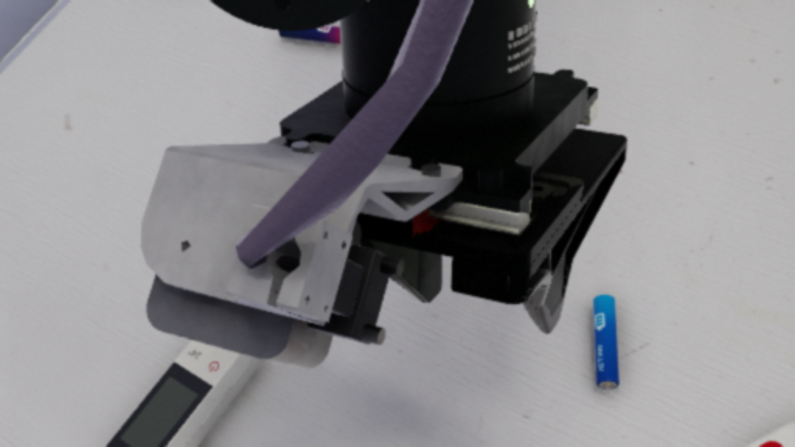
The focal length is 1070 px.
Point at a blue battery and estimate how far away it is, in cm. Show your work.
Position in the image: (607, 304)
Edge pixels: (604, 295), (607, 389)
Apparent size = sqrt((607 - 604)^2 + (389 - 295)^2) = 94 px
Real size ≈ 4.5 cm
Distance = focal length * real size / apparent size = 1070 * 4.5 / 94 = 51.2 cm
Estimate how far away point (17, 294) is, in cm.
57.9
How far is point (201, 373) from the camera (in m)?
0.501
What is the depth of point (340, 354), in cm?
51.5
